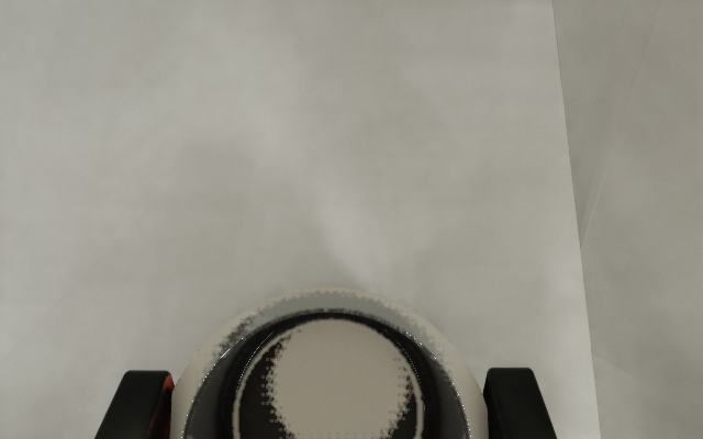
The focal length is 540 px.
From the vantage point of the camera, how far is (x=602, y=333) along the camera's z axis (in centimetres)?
16.9

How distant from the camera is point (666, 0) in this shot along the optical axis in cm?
13.4

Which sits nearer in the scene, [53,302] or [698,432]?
[698,432]

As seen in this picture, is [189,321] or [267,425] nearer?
[267,425]

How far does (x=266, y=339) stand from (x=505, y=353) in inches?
3.11

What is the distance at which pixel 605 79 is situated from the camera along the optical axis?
165 millimetres

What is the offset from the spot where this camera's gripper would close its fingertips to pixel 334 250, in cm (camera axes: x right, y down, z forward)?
(-0.2, -2.0, 8.7)

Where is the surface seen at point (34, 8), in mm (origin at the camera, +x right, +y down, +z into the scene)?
(-120, -80, 203)

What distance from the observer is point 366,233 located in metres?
0.18

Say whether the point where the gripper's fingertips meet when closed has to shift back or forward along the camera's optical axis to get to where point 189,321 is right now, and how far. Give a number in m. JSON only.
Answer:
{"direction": "forward", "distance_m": 0.081}

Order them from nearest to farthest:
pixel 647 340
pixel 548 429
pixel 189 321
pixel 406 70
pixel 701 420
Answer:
pixel 548 429
pixel 701 420
pixel 647 340
pixel 189 321
pixel 406 70

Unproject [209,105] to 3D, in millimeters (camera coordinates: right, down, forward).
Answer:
(-52, -41, 194)

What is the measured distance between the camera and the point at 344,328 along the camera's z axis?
15.4 cm

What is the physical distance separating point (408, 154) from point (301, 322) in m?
0.07

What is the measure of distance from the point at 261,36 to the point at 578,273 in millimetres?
142

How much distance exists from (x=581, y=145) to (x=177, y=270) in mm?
143

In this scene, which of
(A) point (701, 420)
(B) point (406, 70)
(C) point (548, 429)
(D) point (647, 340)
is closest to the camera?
(C) point (548, 429)

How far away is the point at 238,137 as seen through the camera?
0.19 metres

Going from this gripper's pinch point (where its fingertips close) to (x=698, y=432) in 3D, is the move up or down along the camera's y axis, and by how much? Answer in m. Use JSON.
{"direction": "down", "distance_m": 0.019}

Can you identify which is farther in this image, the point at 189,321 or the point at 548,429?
the point at 189,321

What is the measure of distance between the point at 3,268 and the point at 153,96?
0.254ft

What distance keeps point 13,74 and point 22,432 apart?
0.12m

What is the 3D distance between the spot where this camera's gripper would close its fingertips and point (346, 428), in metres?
0.06

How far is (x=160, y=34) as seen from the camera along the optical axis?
201mm

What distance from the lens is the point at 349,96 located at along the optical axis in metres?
0.20

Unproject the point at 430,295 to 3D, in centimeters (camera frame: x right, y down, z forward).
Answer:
(2.6, 2.6, 18.0)

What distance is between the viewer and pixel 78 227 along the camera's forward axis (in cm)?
18.4
